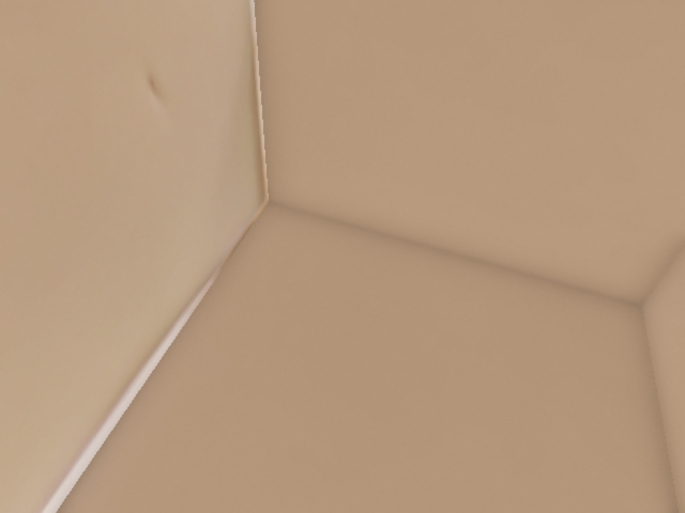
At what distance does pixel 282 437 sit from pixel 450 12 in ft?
0.729

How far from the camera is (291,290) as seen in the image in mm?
312

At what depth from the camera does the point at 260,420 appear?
0.815ft

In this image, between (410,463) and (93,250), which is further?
(410,463)

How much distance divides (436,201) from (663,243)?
5.07 inches

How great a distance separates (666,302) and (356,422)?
18.6cm

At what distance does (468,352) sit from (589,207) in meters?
0.107

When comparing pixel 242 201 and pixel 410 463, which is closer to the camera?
pixel 410 463

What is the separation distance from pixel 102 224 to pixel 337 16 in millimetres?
163

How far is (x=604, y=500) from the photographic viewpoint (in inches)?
8.95

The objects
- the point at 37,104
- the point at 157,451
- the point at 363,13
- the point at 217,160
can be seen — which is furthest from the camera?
the point at 217,160

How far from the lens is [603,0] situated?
221mm

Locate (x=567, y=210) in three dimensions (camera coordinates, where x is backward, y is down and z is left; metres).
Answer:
(-0.291, -0.027, -0.130)

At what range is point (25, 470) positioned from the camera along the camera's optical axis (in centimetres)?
19.2

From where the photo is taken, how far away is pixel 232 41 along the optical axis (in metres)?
0.270

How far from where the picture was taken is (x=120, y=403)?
0.804ft

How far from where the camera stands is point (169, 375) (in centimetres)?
26.5

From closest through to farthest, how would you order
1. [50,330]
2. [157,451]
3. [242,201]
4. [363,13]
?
[50,330] < [157,451] < [363,13] < [242,201]

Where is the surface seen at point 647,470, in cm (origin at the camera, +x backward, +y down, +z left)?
(-23.8, 10.1, -14.4)

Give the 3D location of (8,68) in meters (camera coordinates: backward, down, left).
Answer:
(-0.146, -0.054, 0.097)

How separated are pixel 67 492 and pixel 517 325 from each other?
24.5 cm

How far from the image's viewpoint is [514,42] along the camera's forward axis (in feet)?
0.804

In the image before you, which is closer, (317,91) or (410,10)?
(410,10)
